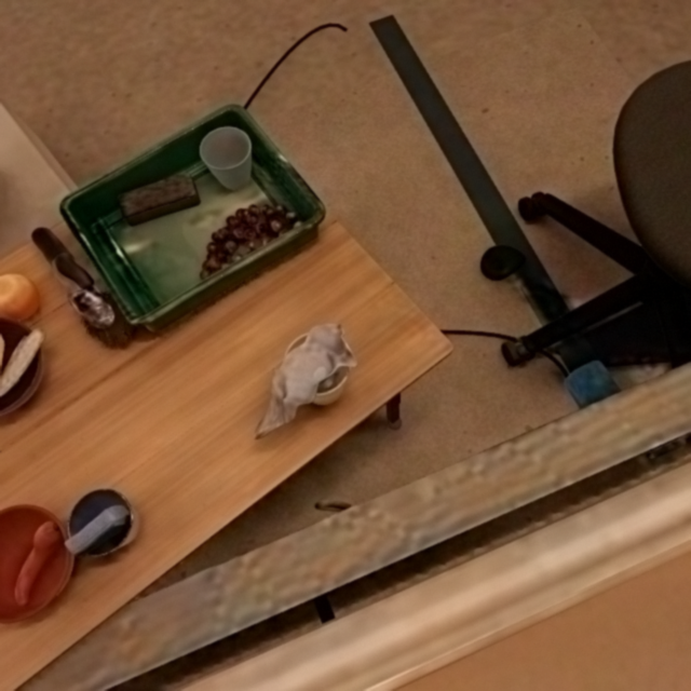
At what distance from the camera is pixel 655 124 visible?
97.1 centimetres

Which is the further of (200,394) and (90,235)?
(90,235)

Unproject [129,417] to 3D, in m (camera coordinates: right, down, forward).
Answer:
(-0.326, 0.108, 0.906)

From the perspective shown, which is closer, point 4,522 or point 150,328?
point 4,522

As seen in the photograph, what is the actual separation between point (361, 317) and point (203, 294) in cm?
24.8

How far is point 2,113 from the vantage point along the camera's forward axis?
135.9cm

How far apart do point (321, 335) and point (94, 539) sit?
382 mm

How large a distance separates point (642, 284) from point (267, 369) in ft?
2.78

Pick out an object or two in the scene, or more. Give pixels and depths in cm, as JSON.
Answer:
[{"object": "translucent cup", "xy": [226, 151], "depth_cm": 102.2}, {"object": "crumpled grey sheet", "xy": [324, 364], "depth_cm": 80.3}, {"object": "office chair", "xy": [653, 168], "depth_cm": 94.2}, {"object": "dark handled brush", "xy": [111, 325], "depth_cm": 92.7}, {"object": "dark eraser", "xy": [138, 200], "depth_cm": 99.7}, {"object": "banana peel", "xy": [31, 344], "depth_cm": 88.0}]

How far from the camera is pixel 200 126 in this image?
1.00 m

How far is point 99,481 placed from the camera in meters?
0.87

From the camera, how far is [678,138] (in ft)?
3.15

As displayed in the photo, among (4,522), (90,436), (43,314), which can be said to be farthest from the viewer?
(43,314)

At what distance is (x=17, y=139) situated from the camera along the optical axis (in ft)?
4.37

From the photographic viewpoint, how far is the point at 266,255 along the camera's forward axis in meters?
0.92

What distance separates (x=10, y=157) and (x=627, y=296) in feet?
4.49

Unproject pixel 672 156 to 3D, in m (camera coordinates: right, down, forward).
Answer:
(0.516, -0.299, 0.949)

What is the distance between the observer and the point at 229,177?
0.98 m
